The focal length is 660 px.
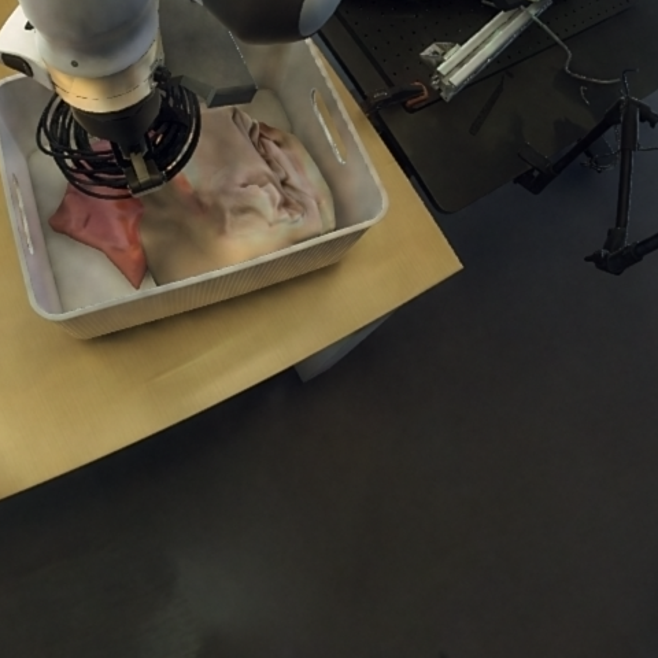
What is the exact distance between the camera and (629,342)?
1.830 m

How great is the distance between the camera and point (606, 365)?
1.796 m

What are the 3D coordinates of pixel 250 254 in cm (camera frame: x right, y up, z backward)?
(-8.8, 8.3, -72.9)

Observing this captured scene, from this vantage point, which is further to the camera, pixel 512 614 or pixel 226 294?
pixel 512 614

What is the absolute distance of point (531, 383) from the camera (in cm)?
173.3

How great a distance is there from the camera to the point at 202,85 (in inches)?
17.41

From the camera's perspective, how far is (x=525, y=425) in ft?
5.590

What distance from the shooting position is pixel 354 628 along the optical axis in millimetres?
1502

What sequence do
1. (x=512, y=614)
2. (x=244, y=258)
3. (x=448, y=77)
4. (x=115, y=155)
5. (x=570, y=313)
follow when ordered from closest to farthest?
(x=115, y=155) → (x=244, y=258) → (x=448, y=77) → (x=512, y=614) → (x=570, y=313)

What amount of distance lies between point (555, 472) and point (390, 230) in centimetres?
111.8

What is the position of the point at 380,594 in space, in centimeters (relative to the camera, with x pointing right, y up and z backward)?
(14.6, -64.7, -153.3)

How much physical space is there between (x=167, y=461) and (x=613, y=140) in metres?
1.664

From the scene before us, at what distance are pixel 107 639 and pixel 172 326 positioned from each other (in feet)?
3.274

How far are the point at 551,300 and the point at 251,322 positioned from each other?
1.239m

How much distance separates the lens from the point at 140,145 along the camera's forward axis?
49.7cm

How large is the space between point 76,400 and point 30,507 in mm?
843

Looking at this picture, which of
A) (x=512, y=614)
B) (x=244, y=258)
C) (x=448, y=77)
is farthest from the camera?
(x=512, y=614)

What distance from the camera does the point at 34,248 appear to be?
0.674 meters

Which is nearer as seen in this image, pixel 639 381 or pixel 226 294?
pixel 226 294

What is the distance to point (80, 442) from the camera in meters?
0.722

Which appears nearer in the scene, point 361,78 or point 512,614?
point 361,78

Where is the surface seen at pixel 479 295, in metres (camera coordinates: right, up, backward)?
(0.405, 0.079, -1.757)

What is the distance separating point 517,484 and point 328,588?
1.775 feet
